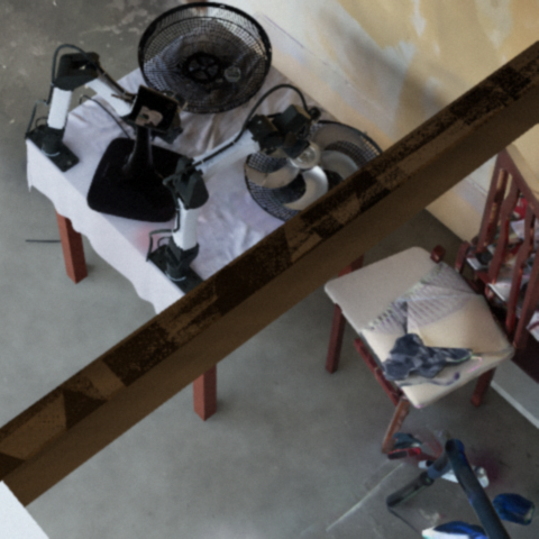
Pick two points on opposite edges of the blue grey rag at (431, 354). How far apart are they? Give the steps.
Physical span ~ 26.1 cm
Edge pixels: (386, 358), (472, 352)
Span in the image = sqrt((472 - 386)**2 + (358 - 352)**2) = 86 px
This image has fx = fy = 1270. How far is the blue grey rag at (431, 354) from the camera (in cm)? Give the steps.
Depth = focal length * physical span / span in the image = 1270 * 26.1 / 86 = 385.4 cm
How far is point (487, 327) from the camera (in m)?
3.97
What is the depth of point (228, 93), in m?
4.13
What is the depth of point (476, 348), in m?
3.94
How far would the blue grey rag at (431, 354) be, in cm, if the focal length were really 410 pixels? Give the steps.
Depth = focal length * physical span / span in the image = 410 * 26.1 / 86 = 124.4 cm
